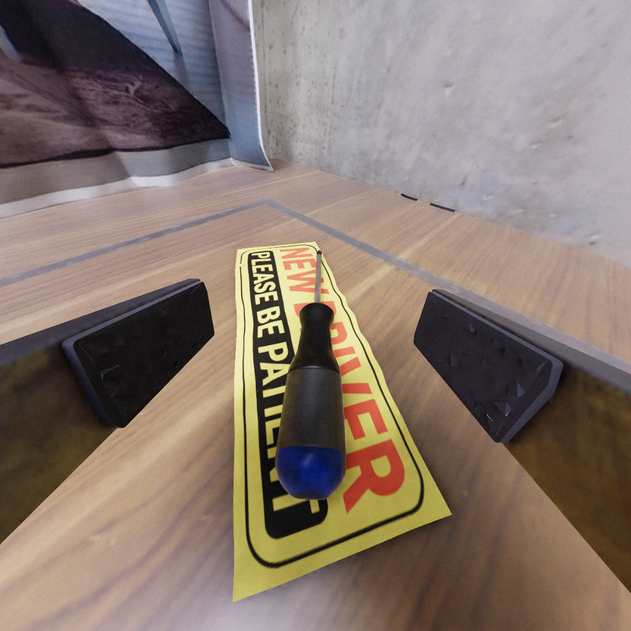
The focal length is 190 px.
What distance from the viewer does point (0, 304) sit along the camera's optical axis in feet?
0.567

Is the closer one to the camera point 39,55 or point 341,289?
point 341,289

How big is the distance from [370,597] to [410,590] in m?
0.017

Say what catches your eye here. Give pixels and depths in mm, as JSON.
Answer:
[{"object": "screwdriver", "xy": [302, 436], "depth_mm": 82}]

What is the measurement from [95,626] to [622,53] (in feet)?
1.868

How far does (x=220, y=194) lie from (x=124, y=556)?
45.1cm

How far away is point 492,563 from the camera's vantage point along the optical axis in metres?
0.085

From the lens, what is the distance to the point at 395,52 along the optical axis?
0.988 feet

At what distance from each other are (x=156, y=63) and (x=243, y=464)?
0.573m

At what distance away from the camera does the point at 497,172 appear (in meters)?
0.292

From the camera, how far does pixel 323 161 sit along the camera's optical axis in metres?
0.480

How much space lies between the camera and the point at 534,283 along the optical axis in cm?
21.5

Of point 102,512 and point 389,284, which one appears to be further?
point 389,284

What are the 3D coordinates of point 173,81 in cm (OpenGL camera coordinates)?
(-24.8, 40.8, -33.0)

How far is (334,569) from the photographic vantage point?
0.083 m

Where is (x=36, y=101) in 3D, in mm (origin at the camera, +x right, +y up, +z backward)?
(-367, 281, -249)

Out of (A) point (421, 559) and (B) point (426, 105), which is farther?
(B) point (426, 105)

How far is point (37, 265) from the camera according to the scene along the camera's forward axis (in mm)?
210
